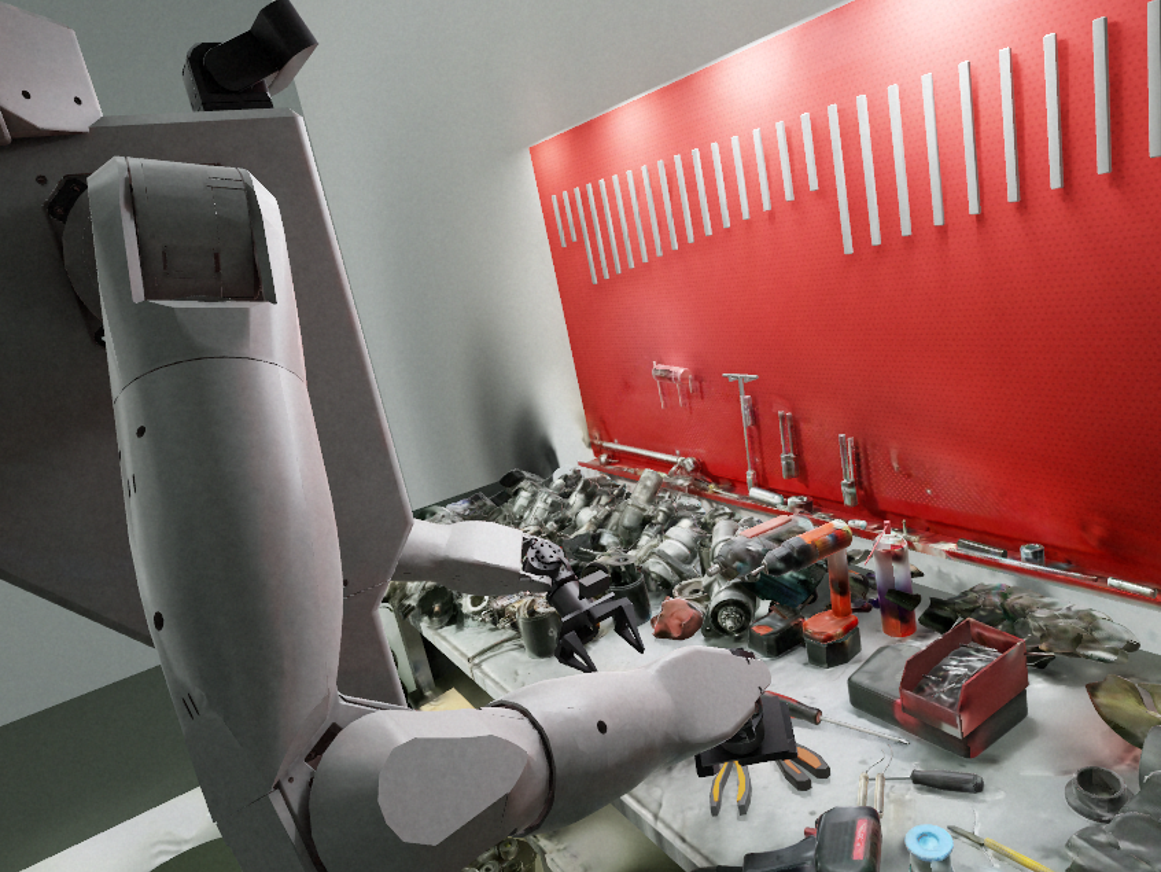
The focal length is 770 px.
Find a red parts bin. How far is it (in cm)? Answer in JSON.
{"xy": [961, 698], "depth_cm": 95.8}
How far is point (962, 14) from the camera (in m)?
1.085
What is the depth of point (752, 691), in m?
0.763
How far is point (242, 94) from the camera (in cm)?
73.9
